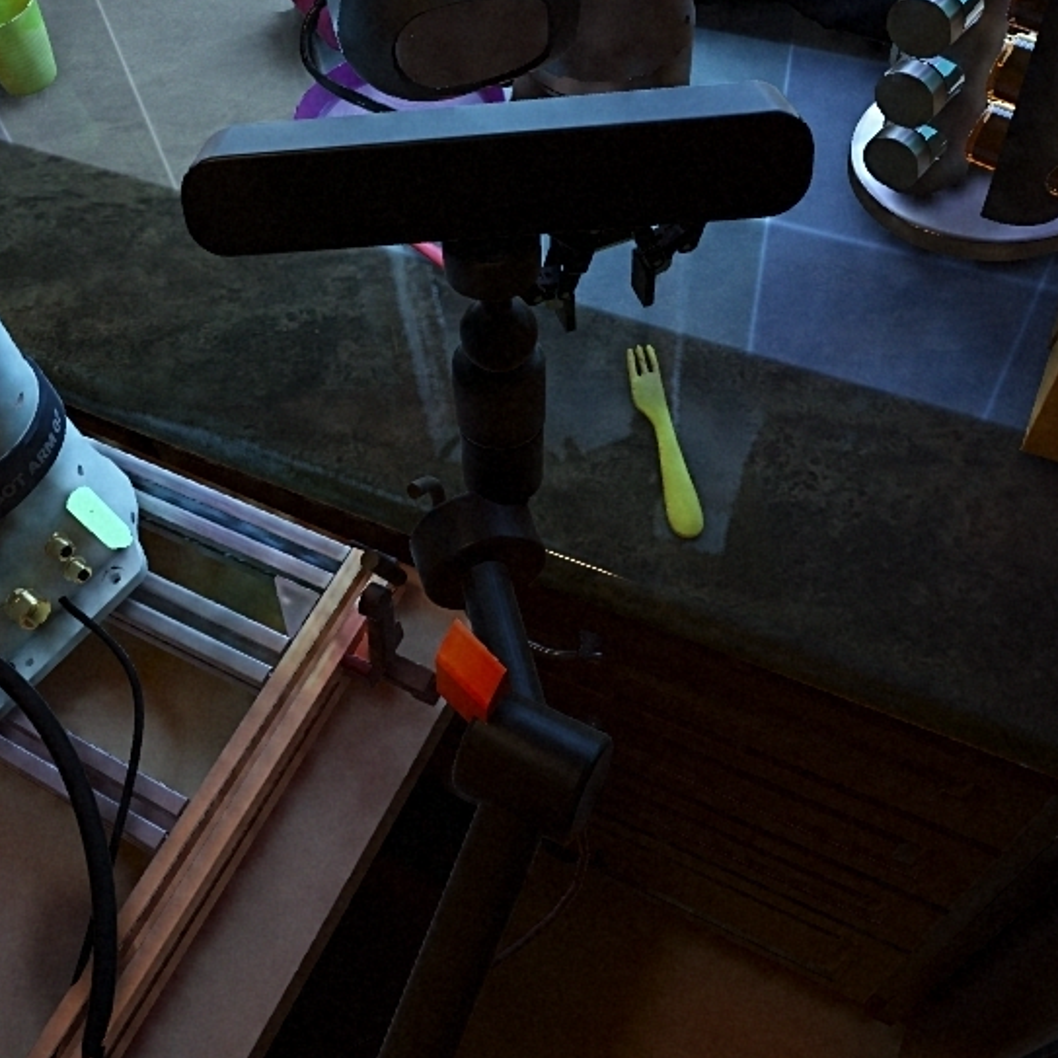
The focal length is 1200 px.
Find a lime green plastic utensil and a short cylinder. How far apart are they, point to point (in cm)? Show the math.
Lime green plastic utensil: pixel (671, 458), depth ≈ 80.5 cm
Short cylinder: pixel (891, 151), depth ≈ 82.6 cm
Difference in the image plane ≈ 26.4 cm
Depth difference = 82.6 - 80.5 = 2.1 cm
Straight-line distance = sqrt(difference in the image plane^2 + depth difference^2) = sqrt(26.4^2 + 2.1^2) = 26.5 cm
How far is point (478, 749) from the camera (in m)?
0.362
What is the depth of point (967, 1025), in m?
1.056
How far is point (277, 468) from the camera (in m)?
0.867
